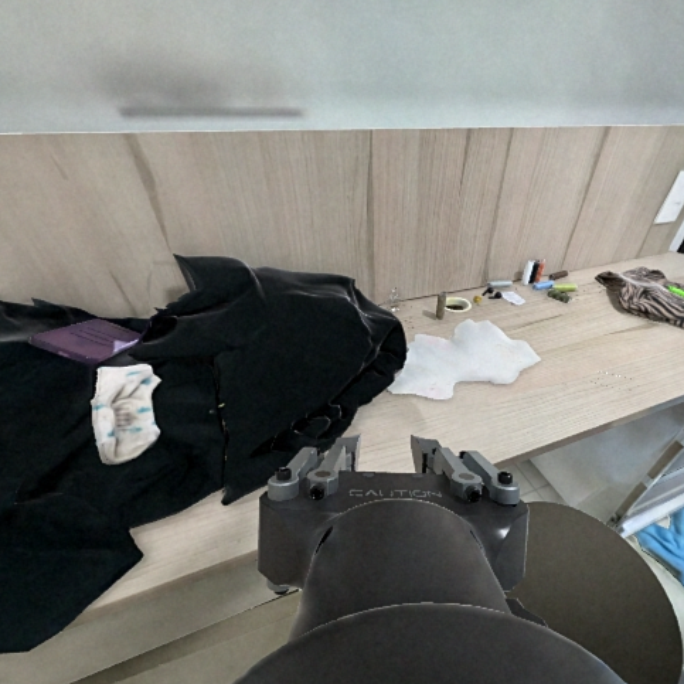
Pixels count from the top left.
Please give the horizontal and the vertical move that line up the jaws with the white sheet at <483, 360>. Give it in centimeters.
You'd go 18.5 centimeters to the right and 4.0 centimeters up.

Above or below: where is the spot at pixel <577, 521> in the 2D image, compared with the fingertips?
In the 2D image, the spot at pixel <577, 521> is below the fingertips.

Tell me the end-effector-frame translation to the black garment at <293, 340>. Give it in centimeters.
The hand-frame displacement from the fingertips to the black garment at <293, 340> is 12.5 centimeters to the left, 7.3 centimeters up and 24.9 centimeters forward.

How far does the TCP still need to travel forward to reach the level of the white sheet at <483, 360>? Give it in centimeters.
That'd be 35.5 centimeters.

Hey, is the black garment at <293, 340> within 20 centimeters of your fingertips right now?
no

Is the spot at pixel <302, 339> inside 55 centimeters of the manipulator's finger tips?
yes

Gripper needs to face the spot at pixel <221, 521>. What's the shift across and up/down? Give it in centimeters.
Move 18.0 centimeters to the left and 13.1 centimeters down to align with the spot at pixel <221, 521>.

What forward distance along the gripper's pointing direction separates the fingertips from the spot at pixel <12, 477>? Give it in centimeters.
Around 13.5 centimeters to go.

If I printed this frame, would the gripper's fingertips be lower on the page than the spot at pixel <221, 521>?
No.

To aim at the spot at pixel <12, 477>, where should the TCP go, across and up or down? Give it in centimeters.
I'd say 39.9 centimeters to the left and 7.7 centimeters down.

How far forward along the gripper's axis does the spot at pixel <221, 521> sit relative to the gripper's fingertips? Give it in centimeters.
Roughly 13.7 centimeters.

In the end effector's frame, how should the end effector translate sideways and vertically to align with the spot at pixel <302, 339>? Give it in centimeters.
The sideways and vertical offset from the gripper's axis to the spot at pixel <302, 339> is 11.4 centimeters to the left and 7.5 centimeters up.

